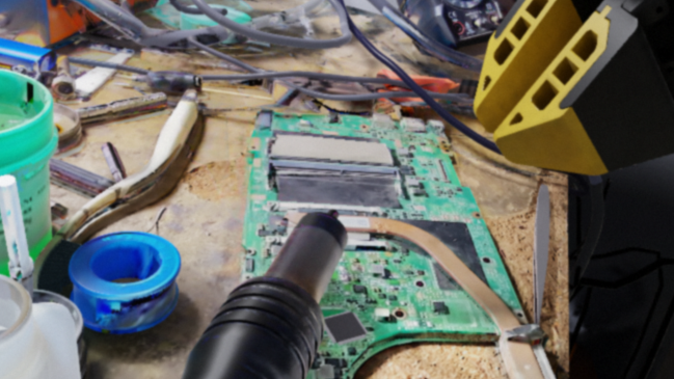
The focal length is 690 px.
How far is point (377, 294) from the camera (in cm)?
30.9
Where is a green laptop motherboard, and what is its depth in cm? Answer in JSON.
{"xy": [430, 231], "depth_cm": 35.9}
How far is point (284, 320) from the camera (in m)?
0.233
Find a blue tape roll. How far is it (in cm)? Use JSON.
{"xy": [135, 259], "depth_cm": 28.6}
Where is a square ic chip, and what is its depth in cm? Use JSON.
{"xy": [347, 329], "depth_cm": 28.3}
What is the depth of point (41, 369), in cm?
17.6
